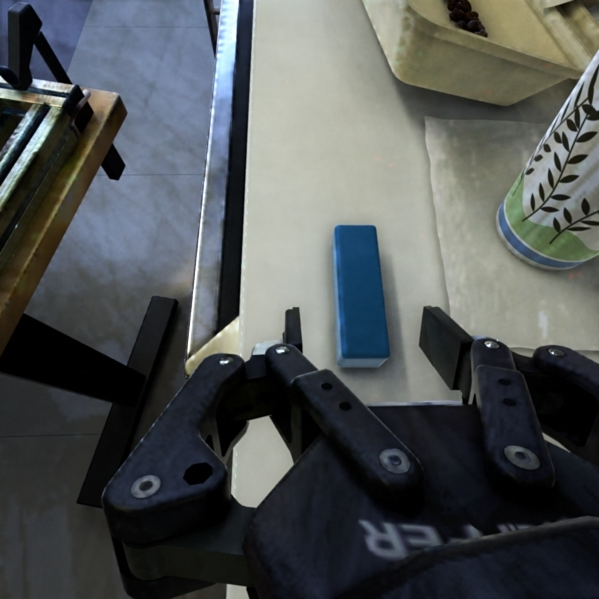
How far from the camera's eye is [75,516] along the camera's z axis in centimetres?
89.4

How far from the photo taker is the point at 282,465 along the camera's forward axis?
0.171 m

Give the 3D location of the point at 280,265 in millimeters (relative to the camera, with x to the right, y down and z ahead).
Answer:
(-12, -21, 215)

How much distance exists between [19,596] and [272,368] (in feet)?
3.876

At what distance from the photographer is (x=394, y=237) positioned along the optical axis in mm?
225

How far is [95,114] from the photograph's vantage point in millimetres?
446

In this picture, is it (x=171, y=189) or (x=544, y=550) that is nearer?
(x=544, y=550)

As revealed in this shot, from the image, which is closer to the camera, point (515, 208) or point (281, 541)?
point (281, 541)

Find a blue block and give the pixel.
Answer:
[351,255]

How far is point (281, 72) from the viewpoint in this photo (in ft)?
0.940

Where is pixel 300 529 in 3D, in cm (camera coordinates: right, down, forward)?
(0.0, 4.1, 6.3)

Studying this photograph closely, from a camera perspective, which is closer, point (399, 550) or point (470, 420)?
point (399, 550)

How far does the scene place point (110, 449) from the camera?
3.043 ft

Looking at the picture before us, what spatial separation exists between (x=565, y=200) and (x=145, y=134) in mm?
1588

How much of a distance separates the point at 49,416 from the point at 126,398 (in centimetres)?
27.8

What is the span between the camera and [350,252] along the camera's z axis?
0.629ft

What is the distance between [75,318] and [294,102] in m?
1.109

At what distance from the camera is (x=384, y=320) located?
17.7 centimetres
